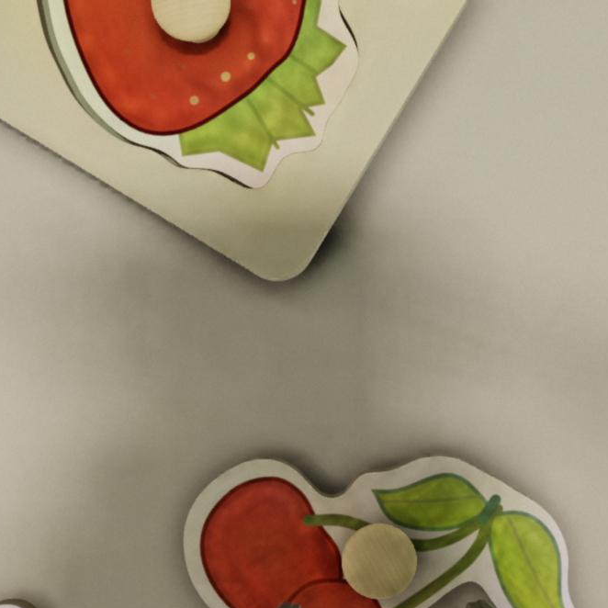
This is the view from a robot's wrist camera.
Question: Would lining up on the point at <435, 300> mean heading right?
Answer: Yep.

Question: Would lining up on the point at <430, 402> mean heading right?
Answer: Yep.

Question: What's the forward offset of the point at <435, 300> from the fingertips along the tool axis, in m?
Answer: 0.055 m.

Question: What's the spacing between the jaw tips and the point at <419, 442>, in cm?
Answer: 3.9 cm.

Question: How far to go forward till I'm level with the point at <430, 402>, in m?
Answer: 0.042 m.

